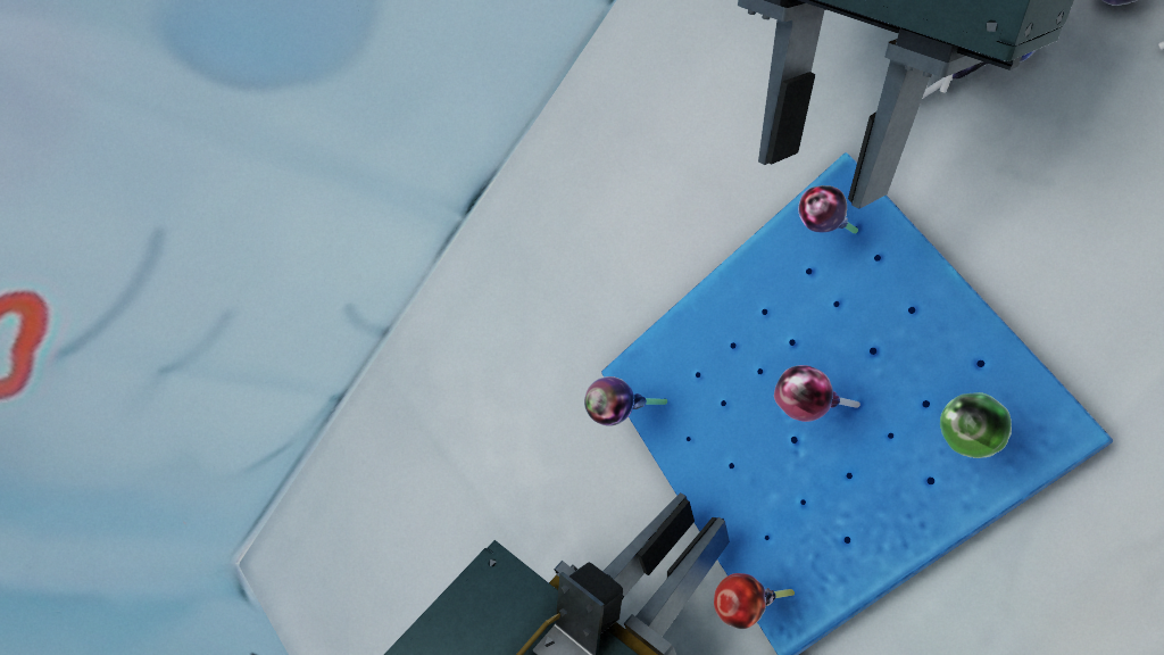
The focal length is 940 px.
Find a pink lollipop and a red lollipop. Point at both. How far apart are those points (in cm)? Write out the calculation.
Pink lollipop: pixel (813, 391), depth ~ 43.9 cm
Red lollipop: pixel (734, 605), depth ~ 44.8 cm
Difference across the image ~ 10.8 cm
Depth difference = 44.8 - 43.9 = 0.9 cm
Total distance = sqrt(difference across the image**2 + depth difference**2) = sqrt(10.8**2 + 0.9**2) = 10.8 cm
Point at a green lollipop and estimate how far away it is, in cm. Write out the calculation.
Pixel: (981, 422)
Opposite edges: (975, 392), (975, 458)
Size in the image = 458 - 392 = 66 px
Physical size ~ 2.8 cm
Distance from the camera = focal length * physical size / size in the image = 940 * 2.8 / 66 = 39.9 cm
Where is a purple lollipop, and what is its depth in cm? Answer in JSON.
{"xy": [618, 397], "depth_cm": 50.1}
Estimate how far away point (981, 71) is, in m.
0.500
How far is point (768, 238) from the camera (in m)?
0.538
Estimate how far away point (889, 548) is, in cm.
47.4
